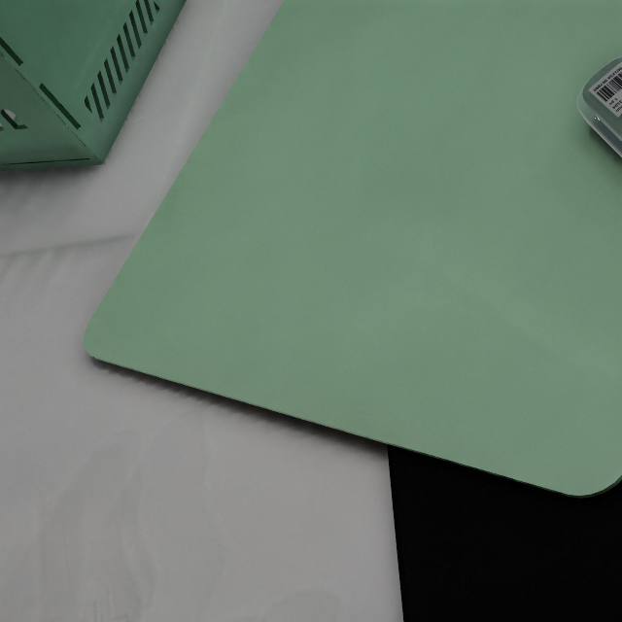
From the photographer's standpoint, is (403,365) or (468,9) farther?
(468,9)

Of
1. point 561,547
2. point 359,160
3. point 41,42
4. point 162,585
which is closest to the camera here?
point 561,547

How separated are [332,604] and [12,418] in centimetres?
16.3

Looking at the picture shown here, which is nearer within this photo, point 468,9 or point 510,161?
point 510,161

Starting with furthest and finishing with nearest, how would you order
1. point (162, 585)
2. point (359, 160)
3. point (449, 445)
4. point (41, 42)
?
point (41, 42) > point (359, 160) > point (162, 585) > point (449, 445)

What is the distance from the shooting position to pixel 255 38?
0.577 meters

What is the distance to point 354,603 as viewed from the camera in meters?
0.401

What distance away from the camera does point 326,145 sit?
50.3cm

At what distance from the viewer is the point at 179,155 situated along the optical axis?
0.558 m

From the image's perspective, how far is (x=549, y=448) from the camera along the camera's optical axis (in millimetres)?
387

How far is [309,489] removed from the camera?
1.418 ft

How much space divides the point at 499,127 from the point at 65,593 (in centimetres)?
19.5

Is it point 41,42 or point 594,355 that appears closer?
point 594,355

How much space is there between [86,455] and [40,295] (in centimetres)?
8.6

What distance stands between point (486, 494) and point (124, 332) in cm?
16.1

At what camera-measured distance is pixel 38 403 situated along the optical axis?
51.6 centimetres

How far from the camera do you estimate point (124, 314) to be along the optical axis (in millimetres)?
511

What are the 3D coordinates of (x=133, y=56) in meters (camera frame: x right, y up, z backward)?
(-0.070, 0.101, -0.593)

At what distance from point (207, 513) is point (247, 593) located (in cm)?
3.4

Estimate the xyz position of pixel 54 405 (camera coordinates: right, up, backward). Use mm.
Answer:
(-87, -32, -511)

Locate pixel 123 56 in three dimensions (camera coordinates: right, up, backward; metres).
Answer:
(-0.074, 0.100, -0.589)

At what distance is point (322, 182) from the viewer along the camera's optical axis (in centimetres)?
49.3

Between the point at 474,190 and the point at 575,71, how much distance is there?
0.159ft
